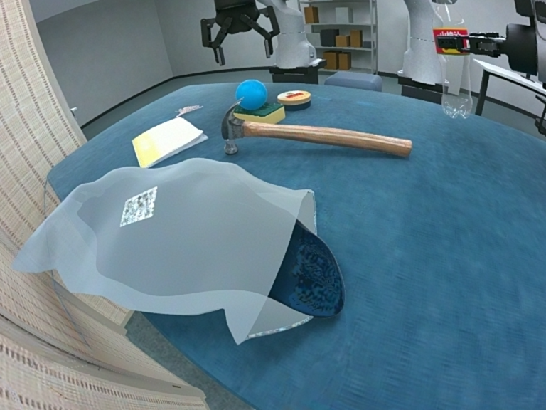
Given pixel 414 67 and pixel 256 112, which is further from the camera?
pixel 414 67

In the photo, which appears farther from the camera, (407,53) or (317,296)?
(407,53)

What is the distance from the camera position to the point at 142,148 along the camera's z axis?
468mm

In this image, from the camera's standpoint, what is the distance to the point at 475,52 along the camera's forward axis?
0.20 meters

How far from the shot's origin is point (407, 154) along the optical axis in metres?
0.31

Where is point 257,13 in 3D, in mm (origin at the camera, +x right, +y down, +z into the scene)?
(-29, -342, 335)

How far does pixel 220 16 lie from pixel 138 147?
12.99 inches

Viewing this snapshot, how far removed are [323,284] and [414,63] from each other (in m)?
0.77

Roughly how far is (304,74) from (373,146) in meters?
0.63

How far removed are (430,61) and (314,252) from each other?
741 millimetres

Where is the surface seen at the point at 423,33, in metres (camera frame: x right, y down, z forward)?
(0.449, -0.511, 0.489)

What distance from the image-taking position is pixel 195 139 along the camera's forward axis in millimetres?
454

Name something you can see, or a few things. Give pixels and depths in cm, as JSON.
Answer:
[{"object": "hammer", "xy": [323, 134], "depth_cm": 32.7}, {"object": "translucent plastic bag", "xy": [216, 212], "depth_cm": 18.3}, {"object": "clear plastic bottle", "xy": [448, 22], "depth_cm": 22.0}, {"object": "blue ball", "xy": [253, 87], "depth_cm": 42.2}]

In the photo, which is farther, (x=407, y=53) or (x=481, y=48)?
(x=407, y=53)

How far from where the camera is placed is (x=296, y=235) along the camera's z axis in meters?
0.20

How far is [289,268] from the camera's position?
0.17 meters

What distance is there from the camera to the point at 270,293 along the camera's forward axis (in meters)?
0.16

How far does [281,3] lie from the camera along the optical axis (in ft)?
2.16
